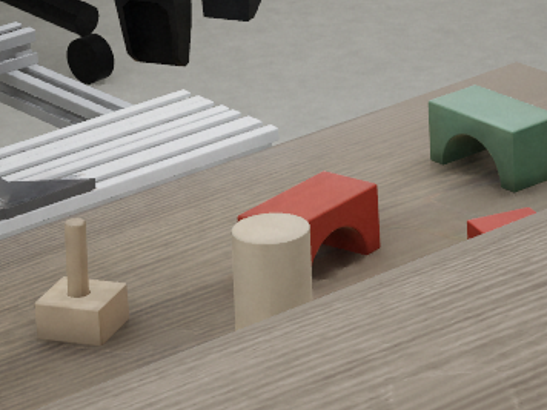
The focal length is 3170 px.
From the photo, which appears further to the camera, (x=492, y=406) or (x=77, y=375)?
(x=77, y=375)

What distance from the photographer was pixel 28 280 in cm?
139.1

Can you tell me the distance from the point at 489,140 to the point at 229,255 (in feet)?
0.454

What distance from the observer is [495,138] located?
144.8cm

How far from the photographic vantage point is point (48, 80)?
5.636ft

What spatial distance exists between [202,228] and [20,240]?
8.2cm

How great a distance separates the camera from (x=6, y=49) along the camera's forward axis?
5.631ft

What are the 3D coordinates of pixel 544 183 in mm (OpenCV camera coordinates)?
(125, -10, 1458)

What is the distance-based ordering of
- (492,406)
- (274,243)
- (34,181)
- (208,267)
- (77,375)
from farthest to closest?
(34,181)
(208,267)
(77,375)
(274,243)
(492,406)

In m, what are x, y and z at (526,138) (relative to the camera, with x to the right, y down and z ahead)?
(0.115, -0.030, 1.443)

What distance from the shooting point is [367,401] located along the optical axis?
0.955 metres

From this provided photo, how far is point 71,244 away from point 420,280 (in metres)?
0.314

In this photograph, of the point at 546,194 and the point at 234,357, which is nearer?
the point at 234,357

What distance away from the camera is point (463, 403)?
3.116ft

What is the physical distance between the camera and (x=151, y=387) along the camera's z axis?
0.973 metres

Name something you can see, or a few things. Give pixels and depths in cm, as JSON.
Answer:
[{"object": "green arch", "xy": [483, 125], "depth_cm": 145.2}]

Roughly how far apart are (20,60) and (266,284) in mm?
561

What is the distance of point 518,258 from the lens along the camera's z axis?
1047 mm
